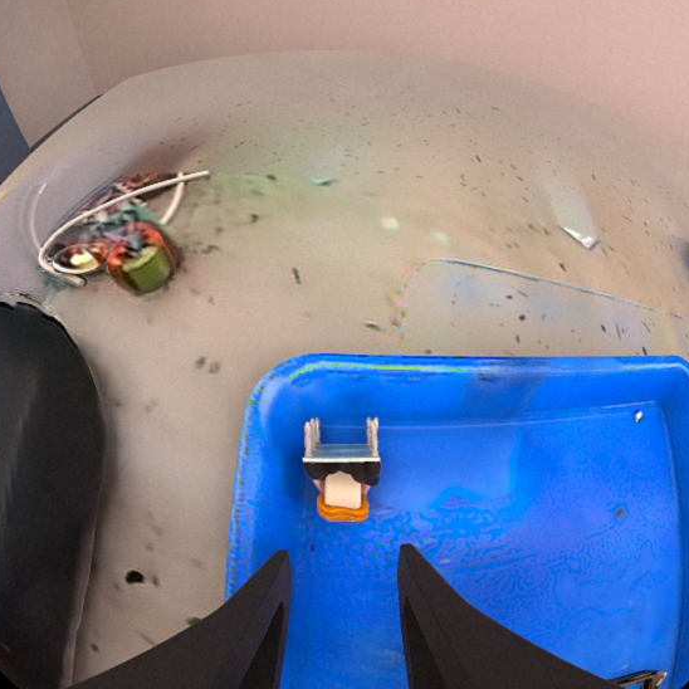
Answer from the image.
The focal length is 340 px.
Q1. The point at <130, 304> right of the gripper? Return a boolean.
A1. false

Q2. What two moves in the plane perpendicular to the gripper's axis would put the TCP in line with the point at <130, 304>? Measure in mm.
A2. The alignment correction needed for the point at <130, 304> in the tool frame is 138 millimetres left and 62 millimetres up.

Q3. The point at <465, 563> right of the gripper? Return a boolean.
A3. true

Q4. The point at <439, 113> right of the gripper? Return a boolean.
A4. true

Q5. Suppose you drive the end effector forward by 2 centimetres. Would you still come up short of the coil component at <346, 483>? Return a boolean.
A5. true

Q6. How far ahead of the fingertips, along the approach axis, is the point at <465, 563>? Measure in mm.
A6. Ignoring sideways offset, the point at <465, 563> is ahead of the fingertips along the approach axis by 26 millimetres.

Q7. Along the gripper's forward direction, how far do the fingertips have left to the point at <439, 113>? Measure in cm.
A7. Ignoring sideways offset, the point at <439, 113> is ahead of the fingertips along the approach axis by 29.3 centimetres.

